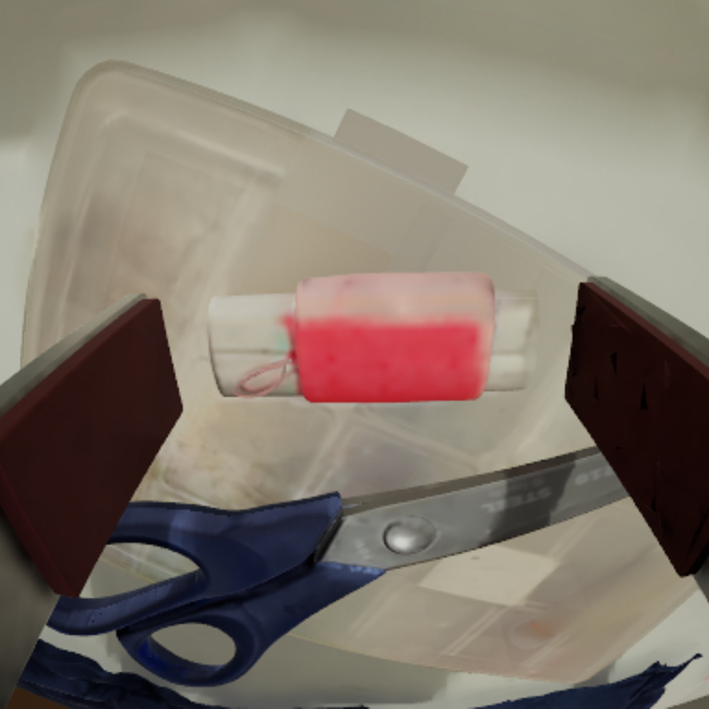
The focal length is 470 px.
The sideways correction needed to align the end effector with the surface at column 143, row 691 is 125 millimetres left.
The sideways correction needed to align the end effector with the surface at column 58, row 667 is 167 millimetres left.
The sideways correction needed to align the end effector with the surface at column 120, row 700 is 144 millimetres left.
